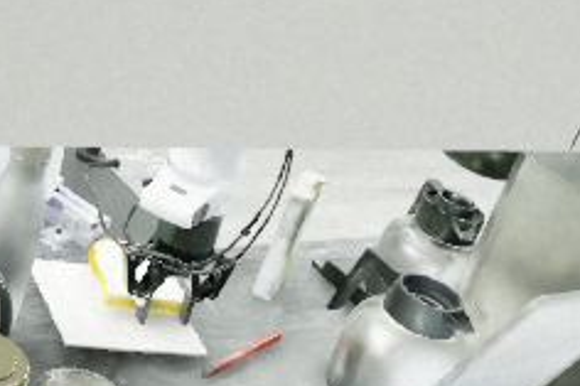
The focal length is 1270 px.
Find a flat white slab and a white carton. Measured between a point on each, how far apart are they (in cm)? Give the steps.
Flat white slab: pixel (74, 306), depth ≈ 154.4 cm
White carton: pixel (281, 252), depth ≈ 173.2 cm
Difference across the image ≈ 25.2 cm
Depth difference = 173.2 - 154.4 = 18.8 cm
Straight-line distance = sqrt(difference across the image^2 + depth difference^2) = sqrt(25.2^2 + 18.8^2) = 31.4 cm
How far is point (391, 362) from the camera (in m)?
1.554
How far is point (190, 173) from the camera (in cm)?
142.4
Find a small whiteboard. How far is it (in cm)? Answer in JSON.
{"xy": [514, 365], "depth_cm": 142.0}
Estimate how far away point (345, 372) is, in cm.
159.5
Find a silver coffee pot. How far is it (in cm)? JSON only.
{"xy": [389, 367], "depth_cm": 155.6}
